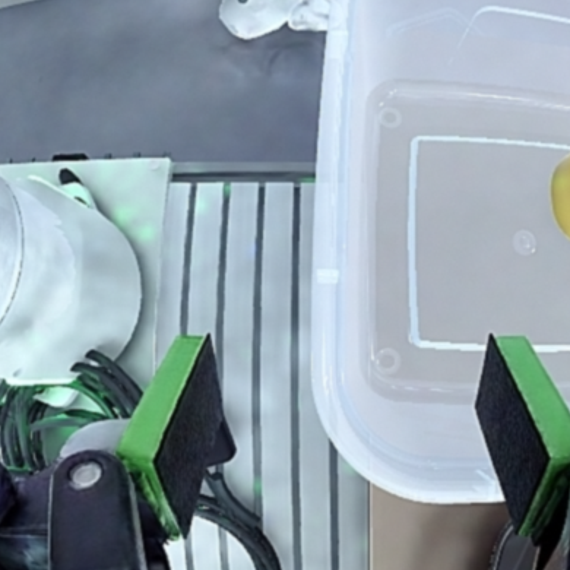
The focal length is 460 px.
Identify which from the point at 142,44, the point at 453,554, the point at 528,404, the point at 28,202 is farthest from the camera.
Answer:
the point at 142,44

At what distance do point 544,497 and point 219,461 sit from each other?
299 millimetres

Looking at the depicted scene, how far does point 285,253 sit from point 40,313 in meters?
0.196

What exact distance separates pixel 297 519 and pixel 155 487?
32.1 cm

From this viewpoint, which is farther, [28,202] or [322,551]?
[322,551]

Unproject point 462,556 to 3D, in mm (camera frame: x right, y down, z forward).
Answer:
(88, 148, 206)

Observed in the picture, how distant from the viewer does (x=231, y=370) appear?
361 mm

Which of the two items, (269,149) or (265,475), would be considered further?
(269,149)

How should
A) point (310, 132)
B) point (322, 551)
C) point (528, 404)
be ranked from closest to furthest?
point (528, 404), point (322, 551), point (310, 132)

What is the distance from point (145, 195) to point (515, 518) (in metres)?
0.369

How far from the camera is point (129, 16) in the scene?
50.97 inches

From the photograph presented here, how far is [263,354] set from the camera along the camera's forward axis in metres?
0.361

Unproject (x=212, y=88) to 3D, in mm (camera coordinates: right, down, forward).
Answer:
(-218, -552, 1227)

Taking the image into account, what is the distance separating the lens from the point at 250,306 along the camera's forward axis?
1.204 feet

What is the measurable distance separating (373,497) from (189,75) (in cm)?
129.2

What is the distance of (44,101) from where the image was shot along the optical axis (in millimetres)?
1271

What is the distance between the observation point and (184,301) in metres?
0.376

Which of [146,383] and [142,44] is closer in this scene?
[146,383]

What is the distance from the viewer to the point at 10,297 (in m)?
0.216

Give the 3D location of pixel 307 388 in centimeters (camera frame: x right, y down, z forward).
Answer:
(1.7, 8.0, 35.5)

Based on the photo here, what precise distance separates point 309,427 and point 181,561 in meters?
0.164

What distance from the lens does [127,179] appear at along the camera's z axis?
0.384 metres

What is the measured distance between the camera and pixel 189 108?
4.012 feet
